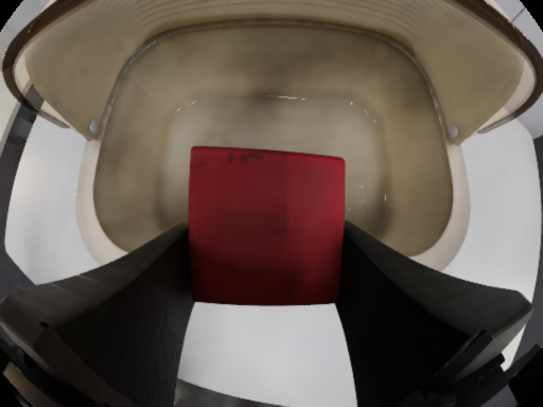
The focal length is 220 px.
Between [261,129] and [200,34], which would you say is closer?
[200,34]

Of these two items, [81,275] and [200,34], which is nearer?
[81,275]

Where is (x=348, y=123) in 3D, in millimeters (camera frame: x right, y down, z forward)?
(110, -115, 291)

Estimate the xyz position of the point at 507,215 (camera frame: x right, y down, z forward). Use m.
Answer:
(0.497, 0.026, 0.274)

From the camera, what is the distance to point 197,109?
0.967 ft

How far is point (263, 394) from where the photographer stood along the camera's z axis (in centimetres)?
23.6

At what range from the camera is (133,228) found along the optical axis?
0.202 meters

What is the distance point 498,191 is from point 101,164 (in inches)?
25.09

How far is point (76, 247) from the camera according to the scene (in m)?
0.266

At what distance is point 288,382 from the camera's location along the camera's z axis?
24.0 cm

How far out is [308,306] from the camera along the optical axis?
258mm

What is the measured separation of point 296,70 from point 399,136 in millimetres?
154

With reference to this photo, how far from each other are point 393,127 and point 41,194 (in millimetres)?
641

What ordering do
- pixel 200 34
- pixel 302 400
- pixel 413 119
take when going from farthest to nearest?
pixel 302 400, pixel 413 119, pixel 200 34

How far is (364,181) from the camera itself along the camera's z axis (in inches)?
10.94

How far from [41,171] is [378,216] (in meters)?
0.643

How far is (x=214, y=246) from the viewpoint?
64mm
